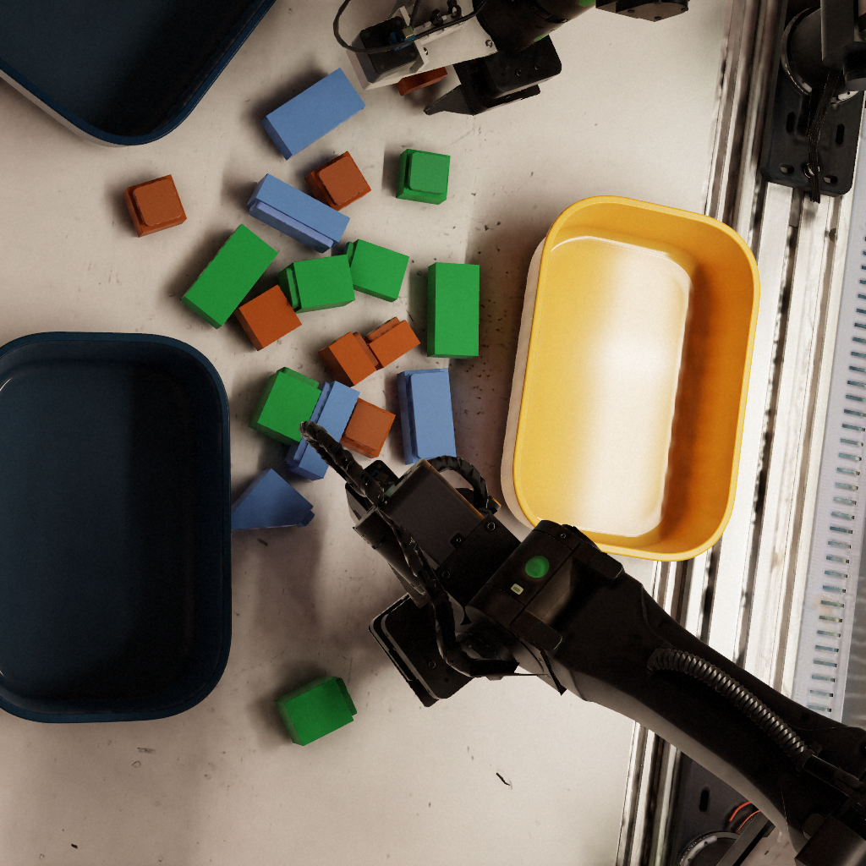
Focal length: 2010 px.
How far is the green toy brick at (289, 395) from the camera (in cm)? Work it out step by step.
Physical span ≈ 5.0 cm
Opposite edges: (271, 437), (300, 372)
Span in pixels = sqrt((300 - 271)^2 + (437 - 372)^2) = 71 px
Depth = focal length * physical span / span in pixels = 2010 * 5.0 / 71 = 141.5 cm
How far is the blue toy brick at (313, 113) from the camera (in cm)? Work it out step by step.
Physical span ≈ 6.6 cm
Opposite edges: (273, 140), (353, 87)
Span in pixels = sqrt((353 - 273)^2 + (140 - 87)^2) = 96 px
Depth = focal length * physical span / span in pixels = 2010 * 6.6 / 96 = 138.2 cm
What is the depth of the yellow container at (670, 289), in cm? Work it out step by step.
Physical span ≈ 24.8 cm
Opposite edges: (608, 553), (656, 203)
Span in pixels = sqrt((656 - 608)^2 + (553 - 203)^2) = 353 px
Depth = focal length * physical span / span in pixels = 2010 * 24.8 / 353 = 141.2 cm
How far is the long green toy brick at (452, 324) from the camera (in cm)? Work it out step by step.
Physical span ≈ 6.6 cm
Opposite edges: (452, 358), (453, 263)
Span in pixels = sqrt((453 - 452)^2 + (358 - 263)^2) = 95 px
Depth = focal length * physical span / span in pixels = 2010 * 6.6 / 95 = 139.6 cm
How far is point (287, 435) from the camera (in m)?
1.338
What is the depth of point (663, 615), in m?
1.083
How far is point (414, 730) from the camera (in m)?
1.379
